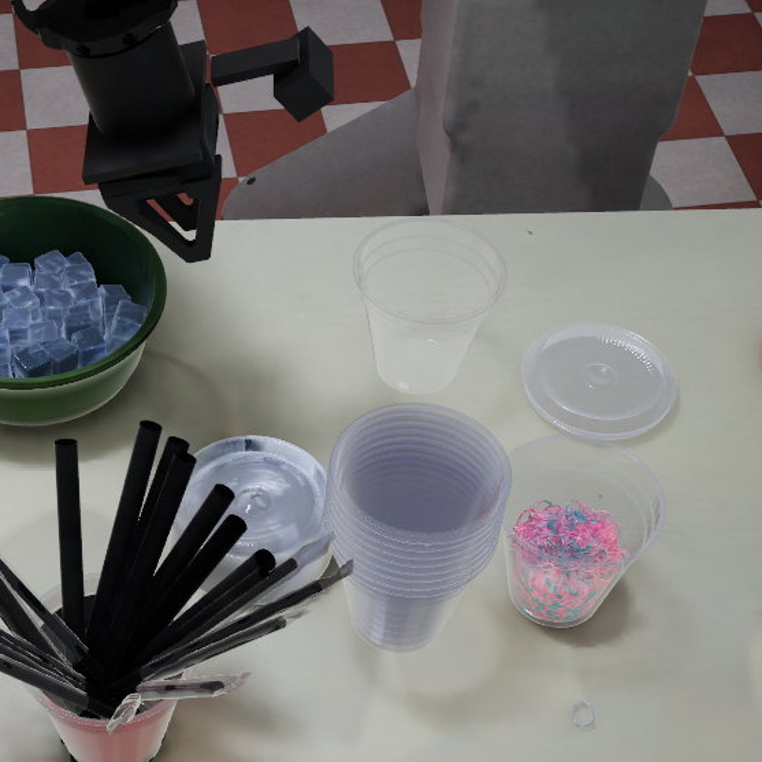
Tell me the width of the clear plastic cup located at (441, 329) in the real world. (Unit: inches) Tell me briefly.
About 3.5 inches.
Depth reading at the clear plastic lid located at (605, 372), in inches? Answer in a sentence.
That's 44.1 inches.
